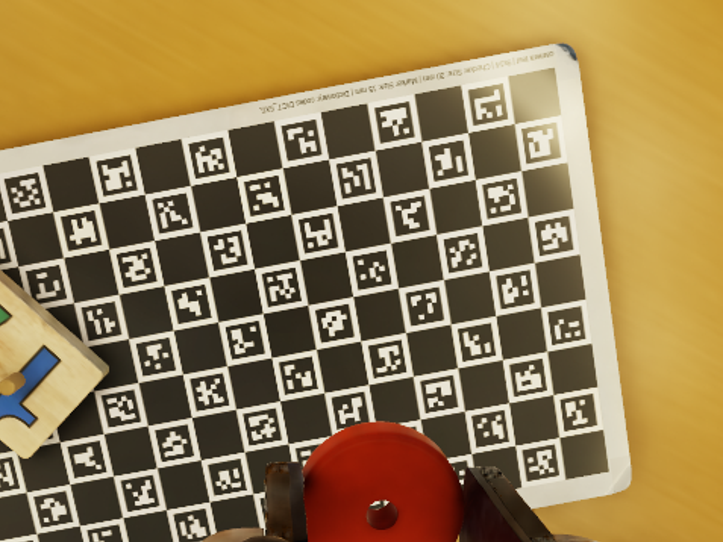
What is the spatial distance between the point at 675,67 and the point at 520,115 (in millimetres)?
73

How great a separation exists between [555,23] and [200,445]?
23.9cm

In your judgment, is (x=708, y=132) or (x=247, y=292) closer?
(x=247, y=292)

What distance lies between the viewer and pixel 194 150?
12.19 inches

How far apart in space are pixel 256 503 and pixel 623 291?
0.636 feet

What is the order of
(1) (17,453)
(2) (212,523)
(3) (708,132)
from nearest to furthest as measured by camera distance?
(1) (17,453) < (2) (212,523) < (3) (708,132)

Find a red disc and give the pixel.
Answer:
[385,533]

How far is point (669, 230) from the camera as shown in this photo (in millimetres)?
351

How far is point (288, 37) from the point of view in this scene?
315 mm

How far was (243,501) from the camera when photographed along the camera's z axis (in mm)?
324

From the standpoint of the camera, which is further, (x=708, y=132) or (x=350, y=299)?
(x=708, y=132)

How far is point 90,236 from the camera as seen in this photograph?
1.007 feet

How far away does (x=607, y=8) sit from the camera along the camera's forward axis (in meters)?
0.331

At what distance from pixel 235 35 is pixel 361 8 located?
0.054m

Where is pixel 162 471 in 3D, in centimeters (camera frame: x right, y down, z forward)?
(-8.9, 9.0, 31.9)

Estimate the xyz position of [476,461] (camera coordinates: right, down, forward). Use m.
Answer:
(0.051, 0.086, 0.335)

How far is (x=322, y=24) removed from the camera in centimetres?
31.6

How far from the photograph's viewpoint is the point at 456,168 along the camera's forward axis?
1.061ft
